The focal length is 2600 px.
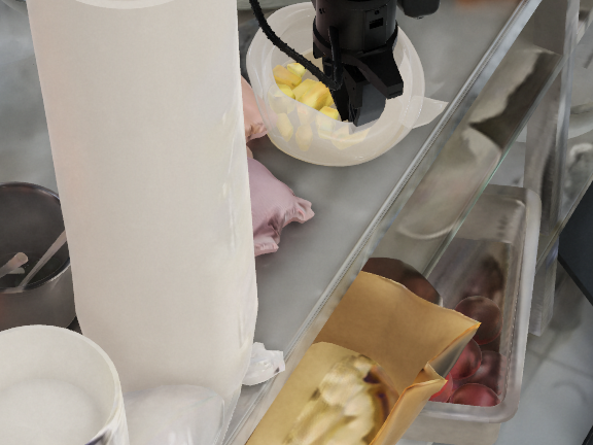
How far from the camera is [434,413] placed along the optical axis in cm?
281.8

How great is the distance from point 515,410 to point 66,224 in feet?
3.151

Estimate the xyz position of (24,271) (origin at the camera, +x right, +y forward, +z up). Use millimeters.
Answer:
(-233, 2225, -42)

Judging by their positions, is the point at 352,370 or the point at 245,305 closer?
the point at 245,305

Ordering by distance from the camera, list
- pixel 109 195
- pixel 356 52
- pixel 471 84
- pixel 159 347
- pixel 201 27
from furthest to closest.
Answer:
pixel 471 84, pixel 356 52, pixel 159 347, pixel 109 195, pixel 201 27

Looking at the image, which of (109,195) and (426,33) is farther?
(426,33)

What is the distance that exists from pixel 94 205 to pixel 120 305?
114 mm

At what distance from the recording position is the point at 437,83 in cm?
236.3

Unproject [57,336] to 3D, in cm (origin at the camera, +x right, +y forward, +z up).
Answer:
(-18.1, 196.3, -8.6)

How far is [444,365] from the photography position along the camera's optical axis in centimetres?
238.8

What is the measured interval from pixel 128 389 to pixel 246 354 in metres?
0.099

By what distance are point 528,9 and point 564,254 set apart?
33.18 inches

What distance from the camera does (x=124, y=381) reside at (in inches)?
81.84

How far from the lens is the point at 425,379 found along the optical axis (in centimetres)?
235.9

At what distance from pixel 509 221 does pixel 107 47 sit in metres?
1.342

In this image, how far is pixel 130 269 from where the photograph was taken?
76.53 inches

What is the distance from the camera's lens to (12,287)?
2.120 m

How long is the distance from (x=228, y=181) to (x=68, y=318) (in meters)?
0.341

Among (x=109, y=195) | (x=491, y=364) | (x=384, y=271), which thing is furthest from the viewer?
(x=491, y=364)

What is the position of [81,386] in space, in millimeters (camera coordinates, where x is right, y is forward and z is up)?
(-163, 1979, -125)

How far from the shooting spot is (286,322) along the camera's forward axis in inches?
86.65

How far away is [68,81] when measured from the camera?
1.804 meters

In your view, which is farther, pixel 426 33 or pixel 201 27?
pixel 426 33
